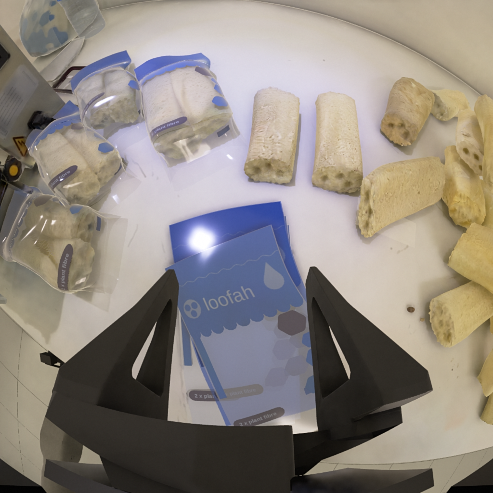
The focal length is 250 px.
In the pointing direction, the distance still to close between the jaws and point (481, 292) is 1.8 in.
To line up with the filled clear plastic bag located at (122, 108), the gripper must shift left.
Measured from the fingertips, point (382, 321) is 9.5 in away.
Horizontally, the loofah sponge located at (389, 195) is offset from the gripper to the right.
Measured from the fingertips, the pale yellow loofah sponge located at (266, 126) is 8.8 in away.
